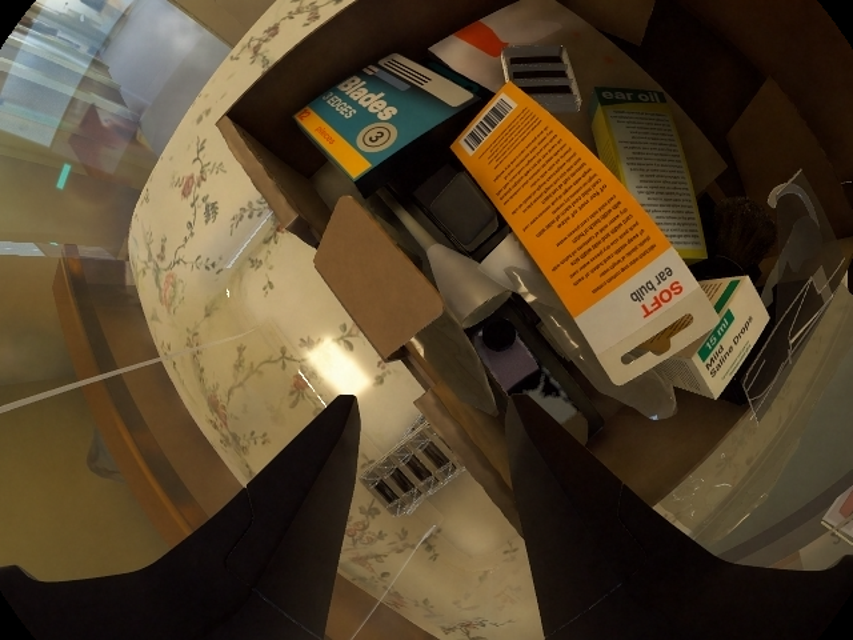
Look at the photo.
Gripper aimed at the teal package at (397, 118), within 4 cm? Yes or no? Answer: No
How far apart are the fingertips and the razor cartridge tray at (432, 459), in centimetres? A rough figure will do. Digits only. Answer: 14
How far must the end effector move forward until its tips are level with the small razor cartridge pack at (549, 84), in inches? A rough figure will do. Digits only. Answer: 6
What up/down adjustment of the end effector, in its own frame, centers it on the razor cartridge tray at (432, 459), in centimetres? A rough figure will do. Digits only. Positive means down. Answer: 11
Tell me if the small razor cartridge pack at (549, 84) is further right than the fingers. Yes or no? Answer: Yes
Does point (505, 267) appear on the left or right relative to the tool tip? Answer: right
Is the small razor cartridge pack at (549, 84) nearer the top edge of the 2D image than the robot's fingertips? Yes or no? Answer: Yes
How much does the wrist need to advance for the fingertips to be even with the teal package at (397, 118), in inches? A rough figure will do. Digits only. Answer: 5
